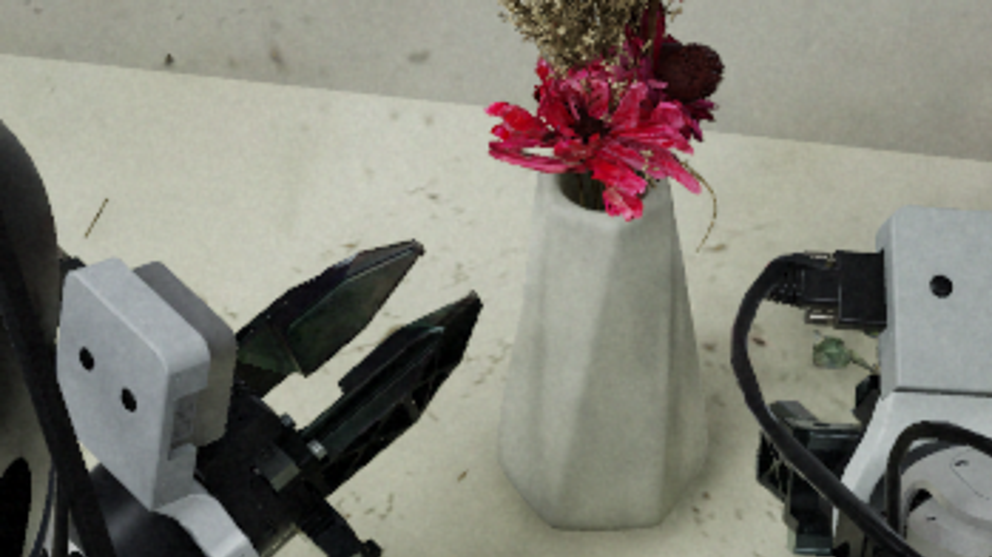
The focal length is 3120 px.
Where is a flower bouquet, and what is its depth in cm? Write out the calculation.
Location: (621, 123)
Endpoints: (483, 110), (715, 110)
Apparent size = 715 - 483 = 232 px
True size ≈ 7.4 cm
Distance from the camera = focal length · true size / apparent size = 3120 · 7.4 / 232 = 99.5 cm
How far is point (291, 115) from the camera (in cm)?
121.3
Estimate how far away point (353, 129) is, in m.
1.209
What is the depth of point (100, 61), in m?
1.229
